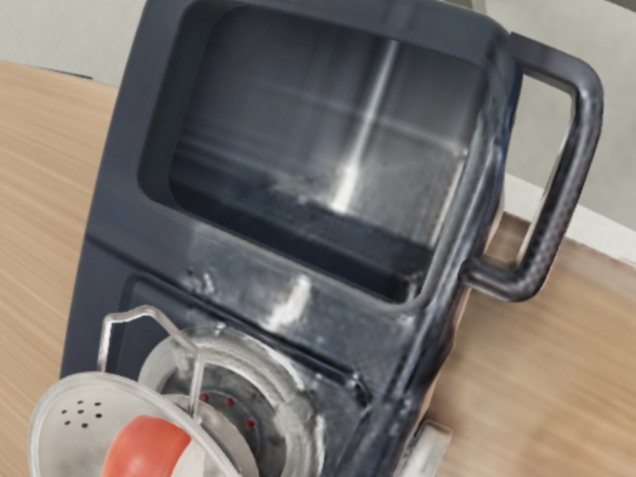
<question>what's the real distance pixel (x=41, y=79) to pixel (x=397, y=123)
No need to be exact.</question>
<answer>Roughly 22 centimeters.</answer>
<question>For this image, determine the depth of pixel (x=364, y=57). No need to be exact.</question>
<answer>Around 19 centimeters.</answer>
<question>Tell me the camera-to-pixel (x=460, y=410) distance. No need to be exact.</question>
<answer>Roughly 20 centimeters.</answer>
